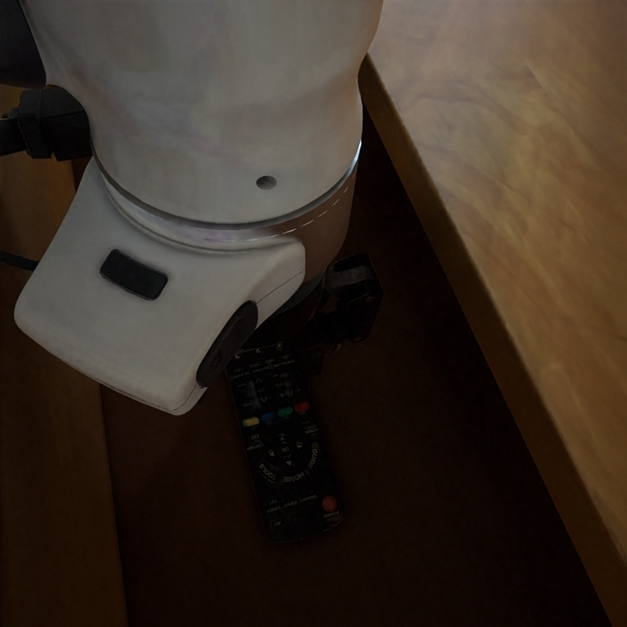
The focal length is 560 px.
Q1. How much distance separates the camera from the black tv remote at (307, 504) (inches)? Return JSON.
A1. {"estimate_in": 13.3}

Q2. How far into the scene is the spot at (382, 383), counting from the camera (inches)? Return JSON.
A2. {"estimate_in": 15.9}

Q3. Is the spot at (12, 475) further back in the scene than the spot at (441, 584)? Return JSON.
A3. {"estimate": false}

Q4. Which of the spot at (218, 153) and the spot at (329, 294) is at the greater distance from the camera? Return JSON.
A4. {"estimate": "spot at (329, 294)"}

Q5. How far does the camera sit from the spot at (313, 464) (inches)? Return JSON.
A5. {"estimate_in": 13.7}

